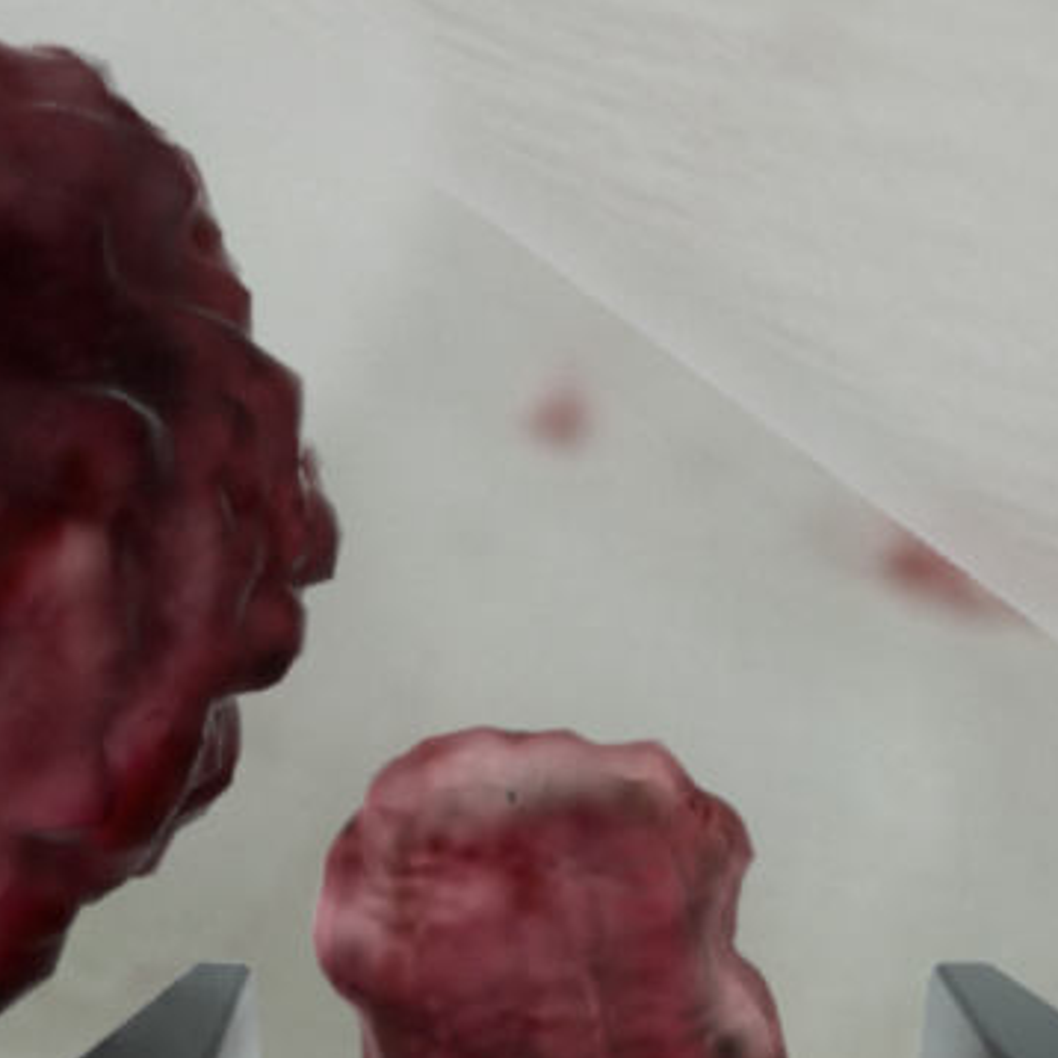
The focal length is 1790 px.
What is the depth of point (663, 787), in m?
0.128
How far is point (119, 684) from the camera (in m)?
0.109
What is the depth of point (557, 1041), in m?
0.122
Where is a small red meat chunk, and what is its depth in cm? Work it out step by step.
Pixel: (468, 958)
Edges: (351, 1008), (735, 946)
Size in the image = sqrt((735 - 351)^2 + (1008 - 946)^2) = 389 px
Physical size: about 2.8 cm
Depth = focal length * physical size / size in the image = 1790 * 2.8 / 389 = 12.9 cm
